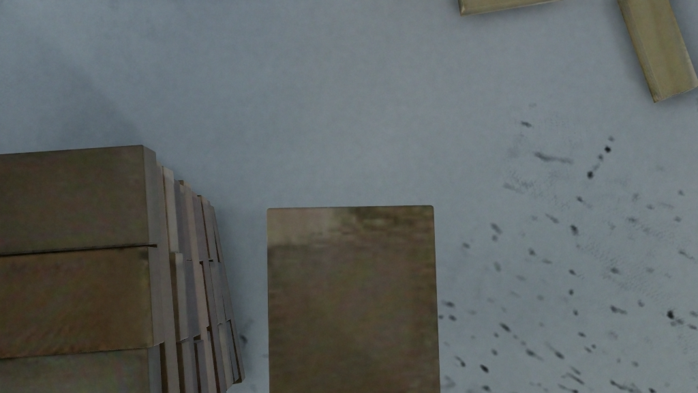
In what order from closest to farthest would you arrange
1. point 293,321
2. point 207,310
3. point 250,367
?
1. point 293,321
2. point 207,310
3. point 250,367

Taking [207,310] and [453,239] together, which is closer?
[207,310]

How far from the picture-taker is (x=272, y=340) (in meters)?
0.110

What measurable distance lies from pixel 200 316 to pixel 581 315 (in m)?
0.165

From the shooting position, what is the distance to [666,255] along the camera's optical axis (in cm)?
34.2

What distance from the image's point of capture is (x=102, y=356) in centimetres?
18.6

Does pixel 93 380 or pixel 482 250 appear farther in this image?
pixel 482 250

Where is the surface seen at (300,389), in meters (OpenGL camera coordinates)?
(-0.006, -0.025, -0.109)

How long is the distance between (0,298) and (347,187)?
0.581 feet

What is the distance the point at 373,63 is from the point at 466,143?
51mm

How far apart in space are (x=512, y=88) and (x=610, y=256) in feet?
0.262

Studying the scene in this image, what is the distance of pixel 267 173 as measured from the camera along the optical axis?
344 millimetres

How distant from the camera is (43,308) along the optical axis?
0.609 feet

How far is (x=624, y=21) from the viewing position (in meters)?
0.350

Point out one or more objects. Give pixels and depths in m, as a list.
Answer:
- brown block (67, 297): 0.186 m
- light block (656, 49): 0.340 m
- tower block (175, 271): 0.212 m

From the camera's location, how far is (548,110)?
1.139 ft

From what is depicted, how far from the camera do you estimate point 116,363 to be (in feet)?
0.608

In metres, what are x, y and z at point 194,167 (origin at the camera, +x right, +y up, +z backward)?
(-0.063, 0.012, -0.343)
